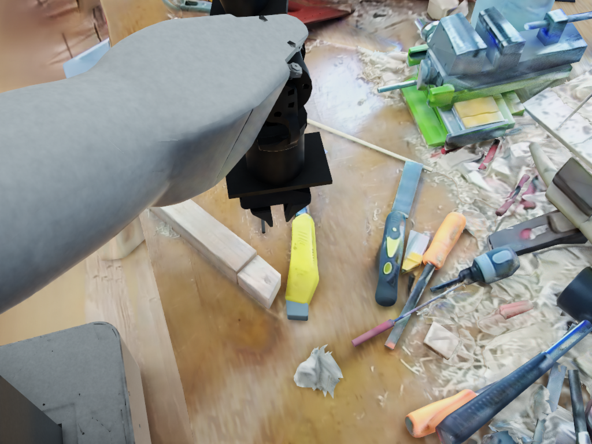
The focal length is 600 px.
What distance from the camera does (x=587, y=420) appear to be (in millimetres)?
610

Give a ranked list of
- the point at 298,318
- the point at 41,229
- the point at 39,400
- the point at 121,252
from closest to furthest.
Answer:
the point at 41,229, the point at 298,318, the point at 39,400, the point at 121,252

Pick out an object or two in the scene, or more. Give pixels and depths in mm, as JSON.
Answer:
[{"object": "yellow utility knife", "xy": [300, 273], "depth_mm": 711}, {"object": "blue-grey bench vise", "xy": [477, 74], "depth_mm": 814}, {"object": "blue handled screwdriver", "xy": [500, 266], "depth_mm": 692}]

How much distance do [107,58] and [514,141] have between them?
62.0cm

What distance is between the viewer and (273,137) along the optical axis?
1.713 feet

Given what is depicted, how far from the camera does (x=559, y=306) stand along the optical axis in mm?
683

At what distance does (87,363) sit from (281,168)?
2.600 ft

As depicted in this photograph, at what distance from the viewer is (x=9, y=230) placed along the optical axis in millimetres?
277

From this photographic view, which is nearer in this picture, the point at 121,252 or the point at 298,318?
the point at 298,318

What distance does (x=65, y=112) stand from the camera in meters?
0.314

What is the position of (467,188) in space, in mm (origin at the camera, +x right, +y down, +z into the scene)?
(227, -45, 793)

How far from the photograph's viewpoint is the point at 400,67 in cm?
92.8

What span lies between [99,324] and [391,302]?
74.5 cm

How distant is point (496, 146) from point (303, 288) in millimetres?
349

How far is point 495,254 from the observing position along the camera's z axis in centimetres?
69.7

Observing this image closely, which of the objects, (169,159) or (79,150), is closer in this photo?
(79,150)

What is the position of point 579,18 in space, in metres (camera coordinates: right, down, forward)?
(0.391, -0.280, 0.826)

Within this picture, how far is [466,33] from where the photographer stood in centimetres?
79.2
